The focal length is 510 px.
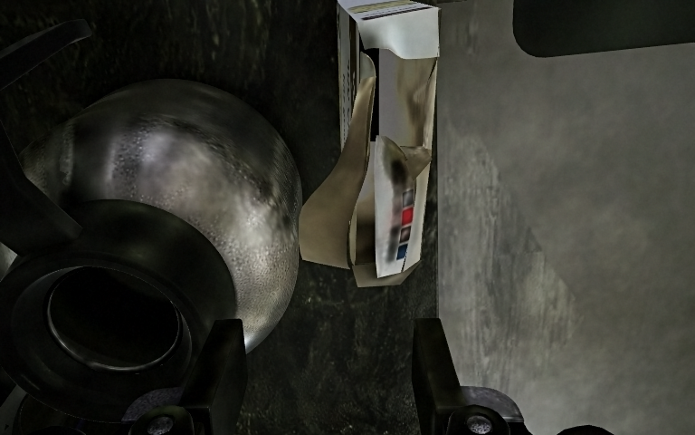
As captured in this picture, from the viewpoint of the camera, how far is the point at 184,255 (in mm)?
221

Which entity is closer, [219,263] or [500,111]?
[219,263]

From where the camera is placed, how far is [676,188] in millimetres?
1358

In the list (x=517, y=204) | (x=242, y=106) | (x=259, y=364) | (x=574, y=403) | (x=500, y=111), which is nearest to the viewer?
(x=242, y=106)

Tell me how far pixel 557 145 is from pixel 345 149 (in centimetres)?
123.4

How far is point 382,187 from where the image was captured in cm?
18.2

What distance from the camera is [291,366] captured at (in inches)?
17.32

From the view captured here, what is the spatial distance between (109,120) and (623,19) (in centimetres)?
42.6

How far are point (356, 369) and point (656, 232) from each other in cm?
129.5

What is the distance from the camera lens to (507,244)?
140.5cm

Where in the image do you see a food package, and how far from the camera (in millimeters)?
(407, 62), 228 millimeters

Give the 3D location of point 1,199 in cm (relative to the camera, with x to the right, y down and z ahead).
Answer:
(-12.4, -0.6, 18.2)

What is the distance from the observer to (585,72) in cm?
121.1

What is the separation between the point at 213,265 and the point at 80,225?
57 mm

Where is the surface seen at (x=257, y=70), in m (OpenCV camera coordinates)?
(-0.059, -0.096, 0.331)

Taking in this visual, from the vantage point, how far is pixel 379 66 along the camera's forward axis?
12.95 inches

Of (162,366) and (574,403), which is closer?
(162,366)

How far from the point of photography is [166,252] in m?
0.214
